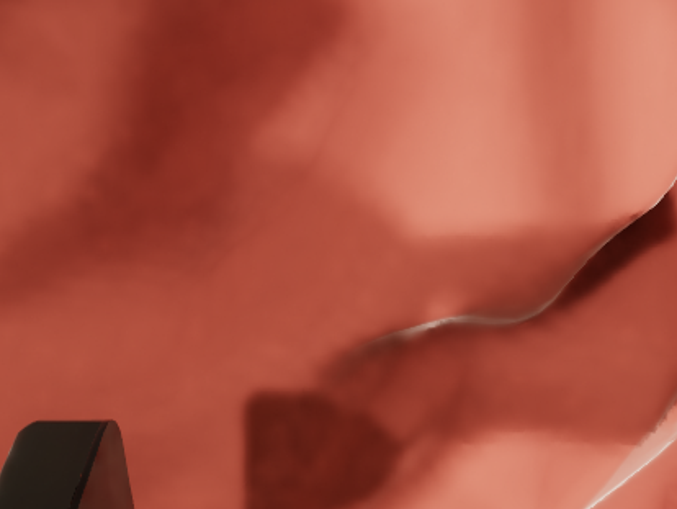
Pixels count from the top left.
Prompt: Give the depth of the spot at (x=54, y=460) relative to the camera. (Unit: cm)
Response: 10.6 cm

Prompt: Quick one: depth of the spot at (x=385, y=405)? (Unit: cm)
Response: 15.3 cm

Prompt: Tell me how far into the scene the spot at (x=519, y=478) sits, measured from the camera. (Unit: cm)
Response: 17.1 cm

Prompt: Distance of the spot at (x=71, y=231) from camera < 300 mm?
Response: yes

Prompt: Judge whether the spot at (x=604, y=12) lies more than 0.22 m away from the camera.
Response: no

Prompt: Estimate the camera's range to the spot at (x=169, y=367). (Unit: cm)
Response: 14.7 cm

